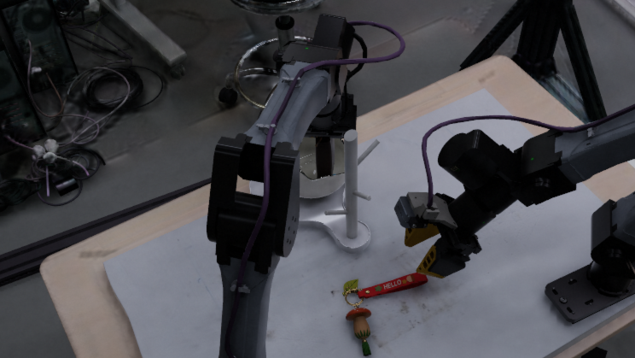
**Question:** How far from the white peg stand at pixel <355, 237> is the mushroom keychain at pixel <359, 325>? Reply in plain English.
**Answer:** I get 17.1 centimeters.

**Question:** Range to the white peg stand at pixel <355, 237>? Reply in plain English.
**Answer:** Roughly 129.9 centimeters.

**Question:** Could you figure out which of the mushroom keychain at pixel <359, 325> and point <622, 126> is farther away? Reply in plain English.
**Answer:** The mushroom keychain at pixel <359, 325> is the more distant one.

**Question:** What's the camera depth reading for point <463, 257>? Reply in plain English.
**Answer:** Looks like 115.0 centimeters.

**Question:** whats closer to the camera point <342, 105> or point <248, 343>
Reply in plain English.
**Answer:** Closer: point <248, 343>

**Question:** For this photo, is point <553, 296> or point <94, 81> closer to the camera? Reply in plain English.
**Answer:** Point <553, 296>, I think.

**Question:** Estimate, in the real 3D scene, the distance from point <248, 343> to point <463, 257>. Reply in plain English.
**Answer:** 37.6 centimeters or so.

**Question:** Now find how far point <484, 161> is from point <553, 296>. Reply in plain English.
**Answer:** roughly 28.5 centimeters

